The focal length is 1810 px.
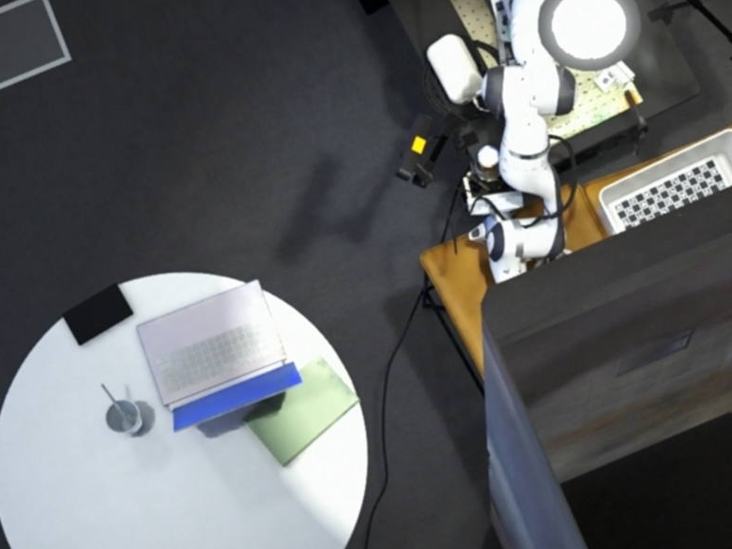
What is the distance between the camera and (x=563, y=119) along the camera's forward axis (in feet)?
15.087

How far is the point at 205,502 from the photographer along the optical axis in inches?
164.02

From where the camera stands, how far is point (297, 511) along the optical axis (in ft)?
13.590

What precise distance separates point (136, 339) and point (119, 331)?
0.148 feet

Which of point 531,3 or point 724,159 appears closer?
point 531,3

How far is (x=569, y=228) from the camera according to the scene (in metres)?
4.582

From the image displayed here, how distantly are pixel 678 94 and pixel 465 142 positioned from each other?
555 millimetres

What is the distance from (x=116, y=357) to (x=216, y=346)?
9.48 inches

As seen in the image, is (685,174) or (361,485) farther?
(685,174)

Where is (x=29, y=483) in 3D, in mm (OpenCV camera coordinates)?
(-785, 488, 4214)

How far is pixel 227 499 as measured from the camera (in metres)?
4.163

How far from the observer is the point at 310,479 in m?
4.157

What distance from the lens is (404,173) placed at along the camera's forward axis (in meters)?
3.995

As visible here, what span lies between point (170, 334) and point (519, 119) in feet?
3.136

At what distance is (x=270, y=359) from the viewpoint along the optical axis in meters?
4.215

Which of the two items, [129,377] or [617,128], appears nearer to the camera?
[129,377]

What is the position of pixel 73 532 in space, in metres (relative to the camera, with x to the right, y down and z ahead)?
(-0.677, 0.597, 4.178)

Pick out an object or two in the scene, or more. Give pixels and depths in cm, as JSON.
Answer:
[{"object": "round table", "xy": [96, 497], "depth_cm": 419.2}, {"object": "green book", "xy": [299, 410], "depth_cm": 416.3}, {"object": "laptop", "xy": [237, 338], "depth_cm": 423.4}, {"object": "dark notebook", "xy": [90, 324], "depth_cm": 427.9}]
